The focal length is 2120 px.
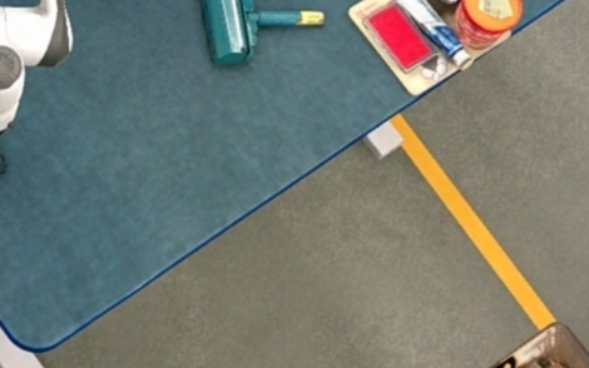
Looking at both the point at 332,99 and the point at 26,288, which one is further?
the point at 332,99

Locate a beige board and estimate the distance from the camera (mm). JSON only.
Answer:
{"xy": [426, 76], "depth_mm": 4020}

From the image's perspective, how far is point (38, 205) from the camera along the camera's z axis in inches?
147.32

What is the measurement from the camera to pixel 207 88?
3.908m

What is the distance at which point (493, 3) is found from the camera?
3993 millimetres

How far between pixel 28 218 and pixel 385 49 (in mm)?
769

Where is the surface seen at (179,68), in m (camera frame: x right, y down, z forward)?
(-0.211, -0.214, 3.910)

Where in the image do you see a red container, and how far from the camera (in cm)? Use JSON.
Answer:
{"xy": [475, 43], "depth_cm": 403.6}

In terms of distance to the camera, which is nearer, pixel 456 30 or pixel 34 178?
pixel 34 178

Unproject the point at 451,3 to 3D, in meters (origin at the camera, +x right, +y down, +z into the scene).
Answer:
(0.302, -0.348, 4.090)

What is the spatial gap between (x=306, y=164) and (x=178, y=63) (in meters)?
0.302

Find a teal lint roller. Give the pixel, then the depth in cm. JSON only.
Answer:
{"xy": [227, 49], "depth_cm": 389.3}

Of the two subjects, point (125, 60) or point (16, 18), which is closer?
point (16, 18)

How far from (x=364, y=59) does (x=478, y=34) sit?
0.219 metres

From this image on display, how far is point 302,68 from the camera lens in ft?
13.029

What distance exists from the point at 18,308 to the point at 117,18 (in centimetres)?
60.0

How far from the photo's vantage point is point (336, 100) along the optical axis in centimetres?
396.3

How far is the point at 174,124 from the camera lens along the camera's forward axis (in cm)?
386.5

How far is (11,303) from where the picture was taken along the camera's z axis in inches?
144.22

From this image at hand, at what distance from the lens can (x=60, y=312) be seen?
3.679m
